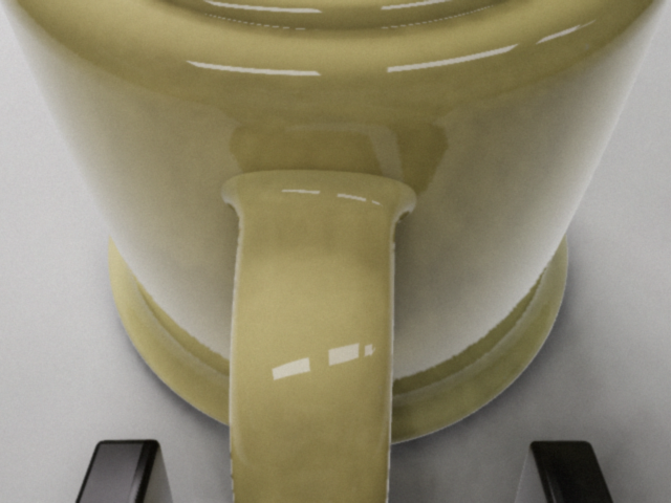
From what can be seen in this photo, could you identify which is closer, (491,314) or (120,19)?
(120,19)

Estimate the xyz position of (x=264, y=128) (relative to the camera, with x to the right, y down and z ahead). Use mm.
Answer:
(-7, -12, 69)

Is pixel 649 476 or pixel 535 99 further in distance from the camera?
pixel 649 476

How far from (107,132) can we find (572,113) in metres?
0.050

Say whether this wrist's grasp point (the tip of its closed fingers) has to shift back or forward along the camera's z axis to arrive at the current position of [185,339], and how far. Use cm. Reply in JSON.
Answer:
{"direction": "forward", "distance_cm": 3.5}

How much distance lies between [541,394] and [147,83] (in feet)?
0.328

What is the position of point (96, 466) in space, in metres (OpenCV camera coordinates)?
(-0.026, 0.023, 0.080)

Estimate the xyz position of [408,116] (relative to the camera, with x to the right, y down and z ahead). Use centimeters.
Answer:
(0.7, -1.2, 6.8)

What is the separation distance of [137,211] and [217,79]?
30 millimetres

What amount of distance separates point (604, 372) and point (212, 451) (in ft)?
0.249

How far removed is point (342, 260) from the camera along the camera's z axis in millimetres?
71

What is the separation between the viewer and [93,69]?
2.84 inches

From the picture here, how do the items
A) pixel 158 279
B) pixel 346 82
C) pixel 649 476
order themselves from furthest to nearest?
pixel 649 476, pixel 158 279, pixel 346 82

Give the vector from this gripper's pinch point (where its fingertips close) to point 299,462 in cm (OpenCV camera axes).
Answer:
(-0.5, -0.8, -2.4)

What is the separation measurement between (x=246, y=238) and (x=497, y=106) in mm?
28

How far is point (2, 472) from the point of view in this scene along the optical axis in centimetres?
13.3

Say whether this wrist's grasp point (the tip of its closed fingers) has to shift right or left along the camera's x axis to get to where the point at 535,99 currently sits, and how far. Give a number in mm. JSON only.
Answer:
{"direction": "right", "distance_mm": 18}

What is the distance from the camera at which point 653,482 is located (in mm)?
131

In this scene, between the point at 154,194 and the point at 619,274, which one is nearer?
the point at 154,194

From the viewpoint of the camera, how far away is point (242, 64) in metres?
0.067

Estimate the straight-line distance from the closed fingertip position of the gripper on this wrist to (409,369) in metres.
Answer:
0.030

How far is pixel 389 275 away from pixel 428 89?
0.72 inches

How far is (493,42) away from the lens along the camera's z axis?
0.223 ft

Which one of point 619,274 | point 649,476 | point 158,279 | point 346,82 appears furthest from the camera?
point 619,274

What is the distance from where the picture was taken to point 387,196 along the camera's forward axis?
0.076 meters

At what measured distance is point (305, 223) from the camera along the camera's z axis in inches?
2.86

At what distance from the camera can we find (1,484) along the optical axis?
13.2cm
